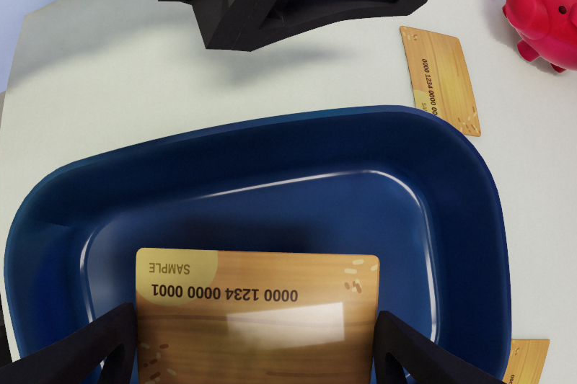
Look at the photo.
What is the lateral distance, with direction, from the gripper tips to the wood-patterned card at <432, 55>? Round it.
5 in to the right
What is the lateral distance, with direction, from the gripper tips to the red toy pig at <547, 23>? Round it.
8 in to the right
What distance along the pointing axis separates the jaws from the red toy pig at <547, 23>? Round it.
5 in
